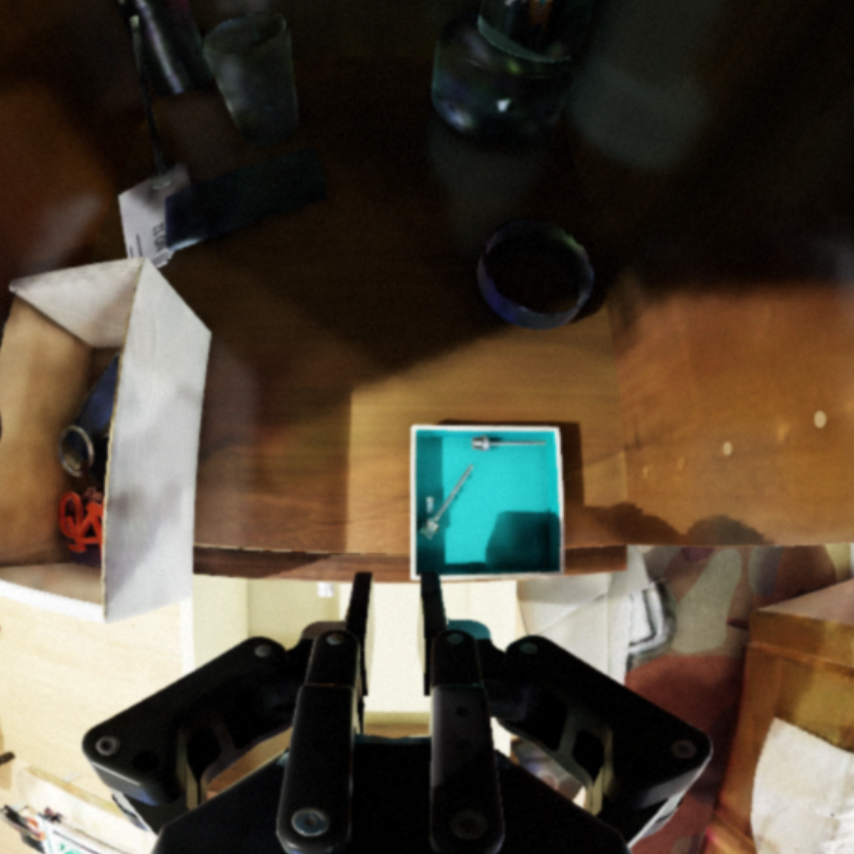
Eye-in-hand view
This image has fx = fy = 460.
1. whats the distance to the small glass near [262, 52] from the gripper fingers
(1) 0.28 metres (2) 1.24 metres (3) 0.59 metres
1
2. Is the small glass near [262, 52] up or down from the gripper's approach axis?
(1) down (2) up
2
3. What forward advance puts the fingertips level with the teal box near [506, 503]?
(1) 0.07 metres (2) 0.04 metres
1
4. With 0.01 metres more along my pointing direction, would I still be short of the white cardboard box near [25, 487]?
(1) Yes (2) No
1
